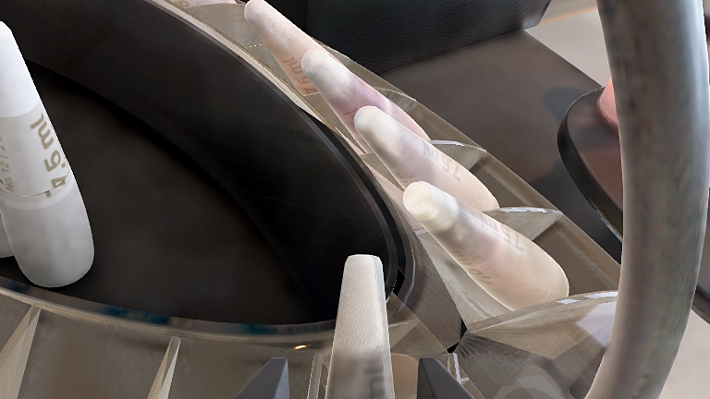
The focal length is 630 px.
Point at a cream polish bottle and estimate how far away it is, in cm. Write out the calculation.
Pixel: (511, 284)
Opposite edges: (464, 269), (502, 223)
Span in pixels = √((502 - 464)² + (269 - 223)²) = 60 px
Physical span ≈ 1.8 cm
Depth = focal length × physical span / span in pixels = 630 × 1.8 / 60 = 18.9 cm
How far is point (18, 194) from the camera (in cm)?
17.0
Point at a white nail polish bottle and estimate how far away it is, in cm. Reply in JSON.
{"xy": [30, 230], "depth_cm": 17.8}
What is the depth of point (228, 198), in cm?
23.9
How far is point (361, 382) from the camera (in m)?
0.14
